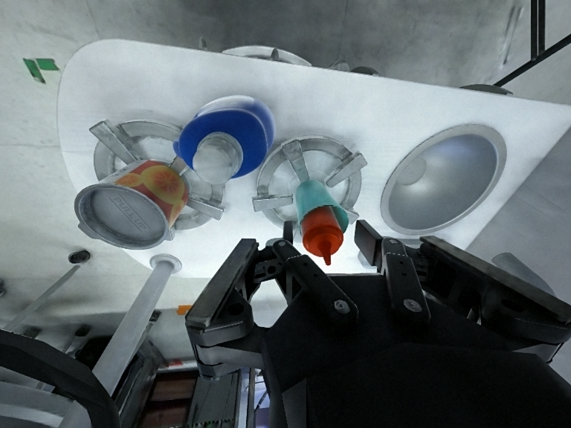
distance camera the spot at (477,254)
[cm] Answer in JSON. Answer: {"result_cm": 32.6}
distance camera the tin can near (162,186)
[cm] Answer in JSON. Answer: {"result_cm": 16.7}
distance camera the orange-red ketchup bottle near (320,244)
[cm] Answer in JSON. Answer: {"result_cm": 15.4}
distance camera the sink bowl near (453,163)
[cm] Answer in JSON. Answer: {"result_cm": 29.3}
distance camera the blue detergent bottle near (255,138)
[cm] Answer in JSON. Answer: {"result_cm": 11.9}
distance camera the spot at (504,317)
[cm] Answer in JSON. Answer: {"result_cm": 7.0}
